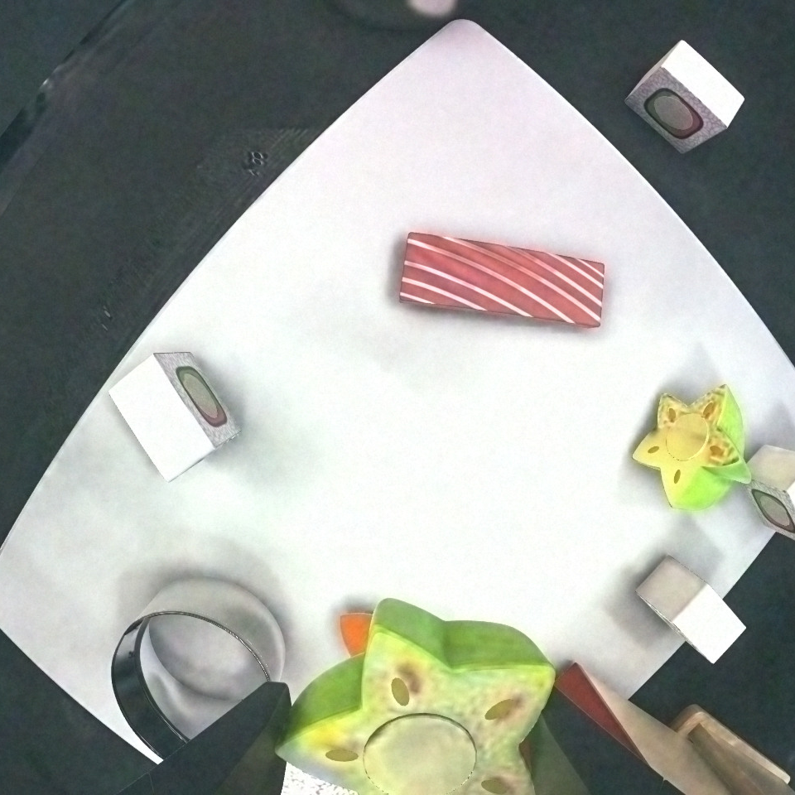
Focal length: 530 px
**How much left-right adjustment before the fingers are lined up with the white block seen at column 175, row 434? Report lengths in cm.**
left by 7.3 centimeters

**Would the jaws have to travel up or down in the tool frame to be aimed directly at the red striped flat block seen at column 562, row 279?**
up

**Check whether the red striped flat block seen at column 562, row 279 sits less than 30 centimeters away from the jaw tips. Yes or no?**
yes

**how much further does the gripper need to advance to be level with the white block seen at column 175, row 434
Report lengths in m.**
0.073 meters

